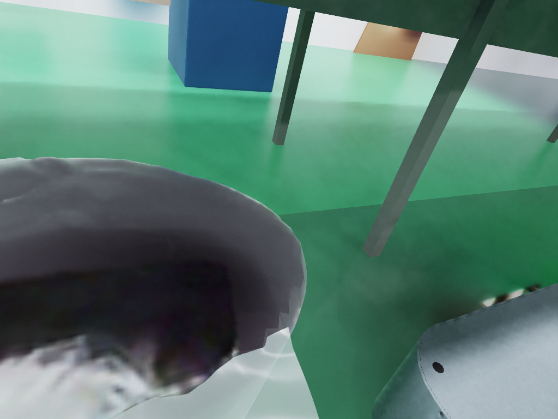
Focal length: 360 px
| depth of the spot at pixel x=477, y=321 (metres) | 0.451 |
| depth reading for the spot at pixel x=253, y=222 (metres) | 0.296 |
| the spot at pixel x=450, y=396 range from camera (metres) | 0.358 |
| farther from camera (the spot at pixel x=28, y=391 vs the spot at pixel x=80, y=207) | spot at pixel x=80, y=207 |
